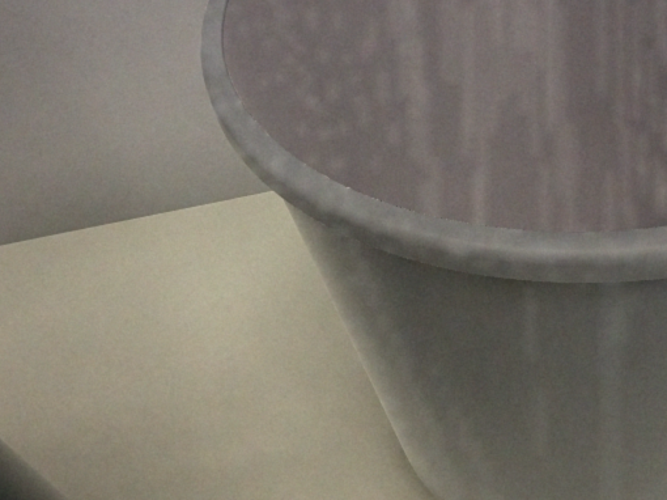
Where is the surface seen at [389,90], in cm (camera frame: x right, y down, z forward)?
(2.8, -7.9, 40.7)

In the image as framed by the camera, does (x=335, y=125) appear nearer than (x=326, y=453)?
Yes

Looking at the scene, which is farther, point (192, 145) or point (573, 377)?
point (192, 145)

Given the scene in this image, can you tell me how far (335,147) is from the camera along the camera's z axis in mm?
387

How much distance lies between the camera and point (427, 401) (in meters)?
0.31

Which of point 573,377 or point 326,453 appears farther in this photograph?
point 326,453

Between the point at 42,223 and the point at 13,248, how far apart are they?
0.06 metres

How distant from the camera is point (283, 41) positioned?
0.33 meters

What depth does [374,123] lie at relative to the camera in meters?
0.41

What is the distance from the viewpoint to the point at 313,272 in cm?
56.3

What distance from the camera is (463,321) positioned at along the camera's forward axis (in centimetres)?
24.0

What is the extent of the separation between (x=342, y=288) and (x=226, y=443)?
0.24m

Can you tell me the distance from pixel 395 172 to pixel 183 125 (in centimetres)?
25.1

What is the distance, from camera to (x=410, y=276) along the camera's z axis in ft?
0.77

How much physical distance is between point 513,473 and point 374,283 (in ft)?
0.41

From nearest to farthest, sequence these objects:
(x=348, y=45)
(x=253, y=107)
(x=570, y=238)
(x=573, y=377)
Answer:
1. (x=570, y=238)
2. (x=573, y=377)
3. (x=253, y=107)
4. (x=348, y=45)

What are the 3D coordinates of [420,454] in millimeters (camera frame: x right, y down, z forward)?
(41, 97, 385)

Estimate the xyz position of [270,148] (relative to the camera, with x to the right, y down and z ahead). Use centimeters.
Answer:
(-1.8, -2.9, 23.2)

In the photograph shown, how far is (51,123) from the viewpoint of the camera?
0.62m

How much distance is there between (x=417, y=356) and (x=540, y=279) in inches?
3.59

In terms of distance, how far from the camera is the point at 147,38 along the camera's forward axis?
0.57 m

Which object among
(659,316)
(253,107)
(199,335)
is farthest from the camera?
(199,335)

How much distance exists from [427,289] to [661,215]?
0.28 meters
